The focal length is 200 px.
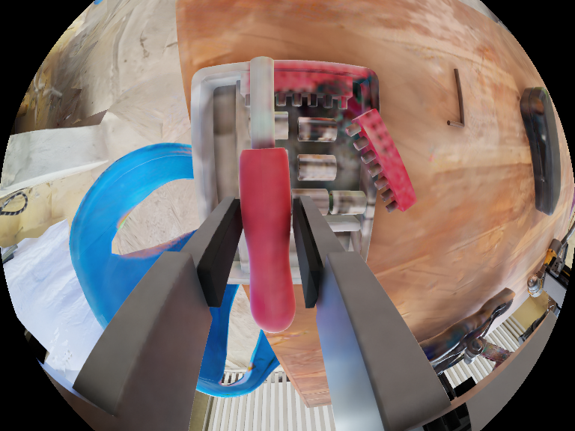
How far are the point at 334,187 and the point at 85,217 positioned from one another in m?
0.231

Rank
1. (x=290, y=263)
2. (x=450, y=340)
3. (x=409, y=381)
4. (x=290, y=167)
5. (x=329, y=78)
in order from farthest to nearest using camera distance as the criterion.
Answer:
(x=450, y=340) > (x=290, y=263) > (x=290, y=167) > (x=329, y=78) > (x=409, y=381)

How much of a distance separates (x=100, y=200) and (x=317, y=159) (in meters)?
0.209

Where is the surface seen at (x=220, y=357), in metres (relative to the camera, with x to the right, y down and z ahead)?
(-0.112, 0.236, 0.260)

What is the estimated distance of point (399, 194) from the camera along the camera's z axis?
0.107 meters

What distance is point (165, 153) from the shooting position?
0.193 metres

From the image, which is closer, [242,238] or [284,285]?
[284,285]

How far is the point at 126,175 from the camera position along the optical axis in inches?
6.27

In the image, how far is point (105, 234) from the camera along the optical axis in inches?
5.87

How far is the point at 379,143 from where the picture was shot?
3.83 inches

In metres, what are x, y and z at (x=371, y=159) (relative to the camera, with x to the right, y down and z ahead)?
(0.048, -0.032, 0.103)

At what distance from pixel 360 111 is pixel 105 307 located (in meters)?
0.315

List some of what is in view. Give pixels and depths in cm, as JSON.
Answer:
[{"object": "thin dark rod", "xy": [456, 72], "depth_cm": 10.3}, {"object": "red bit holder", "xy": [393, 171], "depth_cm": 10.3}, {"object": "red-handled screwdriver", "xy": [272, 285], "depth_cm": 7.2}, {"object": "metallic socket", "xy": [352, 198], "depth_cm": 11.9}]

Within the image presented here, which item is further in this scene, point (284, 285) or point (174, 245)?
point (174, 245)

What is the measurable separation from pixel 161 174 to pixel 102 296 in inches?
6.55

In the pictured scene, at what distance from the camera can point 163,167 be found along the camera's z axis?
20.8 cm

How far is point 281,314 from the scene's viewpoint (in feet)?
0.252

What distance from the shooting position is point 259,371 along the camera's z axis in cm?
30.1
